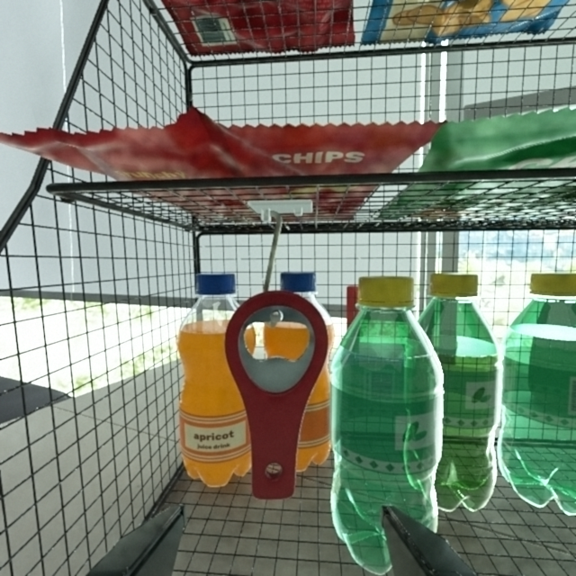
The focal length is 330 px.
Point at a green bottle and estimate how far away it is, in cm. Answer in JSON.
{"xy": [375, 367], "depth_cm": 16.8}
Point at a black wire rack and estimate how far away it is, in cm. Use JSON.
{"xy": [345, 179], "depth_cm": 12.3}
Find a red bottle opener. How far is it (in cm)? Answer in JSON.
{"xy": [283, 381], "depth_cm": 14.8}
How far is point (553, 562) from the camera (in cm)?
19.8
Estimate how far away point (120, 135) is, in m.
0.100
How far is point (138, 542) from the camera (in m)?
0.069
